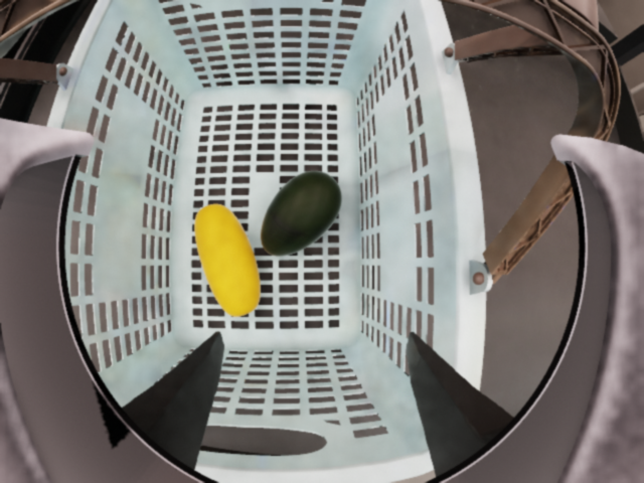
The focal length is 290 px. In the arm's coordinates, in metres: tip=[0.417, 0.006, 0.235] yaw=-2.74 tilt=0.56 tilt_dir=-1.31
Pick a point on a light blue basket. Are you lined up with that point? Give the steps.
Light blue basket: at (452, 314)
Going straight down, the gripper lands at: (303, 293)
Gap right in the picture ≈ 0.080 m
Gap up in the picture ≈ 0.003 m
Picture right, in the arm's axes = (cos(yaw), sin(yaw)) = (cos(-2.74), sin(-2.74)) = (-0.920, -0.391)
Picture up, in the arm's axes = (-sin(yaw), cos(yaw)) = (0.391, -0.920)
Move = gap right × picture right + gap up × picture up = 0.080 × (-0.920, -0.391) + 0.003 × (0.391, -0.920) = (-0.072, -0.034) m
Target = tip + move = (0.417, 0.006) + (-0.072, -0.034) = (0.345, -0.028) m
Distance to move = √((-0.072)² + (-0.034)²) = 0.080 m
Lined up (within 0.02 m)? 0.080 ≥ 0.02, so no
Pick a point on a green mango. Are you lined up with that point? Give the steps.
Green mango: at (297, 204)
Going straight down, the gripper lands at: (303, 293)
Gap right in the picture ≈ -0.007 m
Gap up in the picture ≈ 0.088 m
Picture right, in the arm's axes = (cos(yaw), sin(yaw)) = (cos(-2.74), sin(-2.74)) = (-0.920, -0.391)
Picture up, in the arm's axes = (-sin(yaw), cos(yaw)) = (0.391, -0.920)
Move = gap right × picture right + gap up × picture up = -0.007 × (-0.920, -0.391) + 0.088 × (0.391, -0.920) = (0.041, -0.078) m
Target = tip + move = (0.417, 0.006) + (0.041, -0.078) = (0.458, -0.072) m
Distance to move = √(0.041² + (-0.078)²) = 0.088 m
Lined up (within 0.02 m)? 0.088 ≥ 0.02, so no
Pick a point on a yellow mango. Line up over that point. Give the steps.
Yellow mango: at (223, 270)
Going straight down, the gripper lands at: (303, 293)
Gap right in the picture ≈ -0.078 m
Gap up in the picture ≈ 0.027 m
Picture right, in the arm's axes = (cos(yaw), sin(yaw)) = (cos(-2.74), sin(-2.74)) = (-0.920, -0.391)
Picture up, in the arm's axes = (-sin(yaw), cos(yaw)) = (0.391, -0.920)
Move = gap right × picture right + gap up × picture up = -0.078 × (-0.920, -0.391) + 0.027 × (0.391, -0.920) = (0.082, 0.006) m
Target = tip + move = (0.417, 0.006) + (0.082, 0.006) = (0.499, 0.012) m
Distance to move = √(0.082² + 0.006²) = 0.082 m
Lined up before moving (within 0.02 m)? 0.082 ≥ 0.02, so no
